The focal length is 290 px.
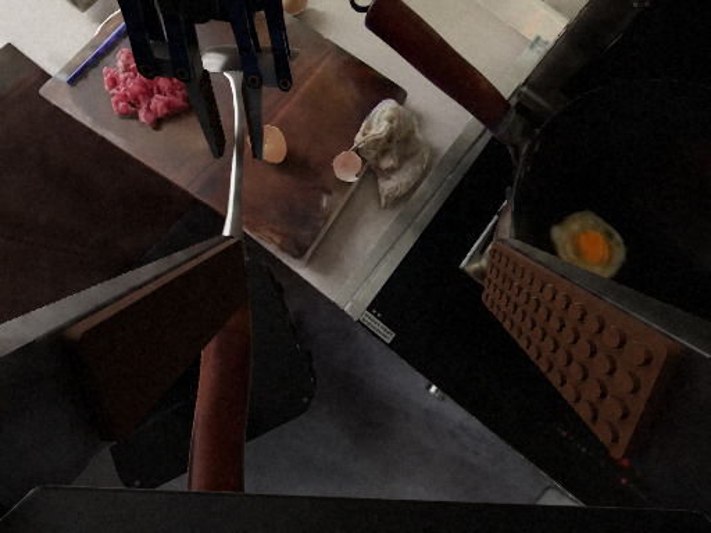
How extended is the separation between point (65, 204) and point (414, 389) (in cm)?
125.3

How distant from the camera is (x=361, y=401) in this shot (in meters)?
1.142

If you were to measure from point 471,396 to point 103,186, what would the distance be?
3.303 feet

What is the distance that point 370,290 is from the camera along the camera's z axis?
42.6 cm

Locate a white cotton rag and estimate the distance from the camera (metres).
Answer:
[389, 133], 0.411 metres

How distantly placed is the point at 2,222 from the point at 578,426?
1176 millimetres

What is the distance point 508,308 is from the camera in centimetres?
7.4

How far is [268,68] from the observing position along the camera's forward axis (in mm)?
175

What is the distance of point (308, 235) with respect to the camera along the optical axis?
395mm

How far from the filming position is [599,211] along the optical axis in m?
0.381

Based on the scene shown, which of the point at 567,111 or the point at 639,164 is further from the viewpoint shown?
the point at 639,164

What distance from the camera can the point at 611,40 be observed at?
14.82 inches

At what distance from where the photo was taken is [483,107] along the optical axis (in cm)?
27.0

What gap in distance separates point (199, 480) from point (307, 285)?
107.2 cm

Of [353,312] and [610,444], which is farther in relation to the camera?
[353,312]

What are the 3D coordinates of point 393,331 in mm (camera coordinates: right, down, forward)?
(56, 95, 419)

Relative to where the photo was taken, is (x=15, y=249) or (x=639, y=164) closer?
(x=639, y=164)

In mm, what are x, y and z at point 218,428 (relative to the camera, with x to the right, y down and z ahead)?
(-70, 82, 145)
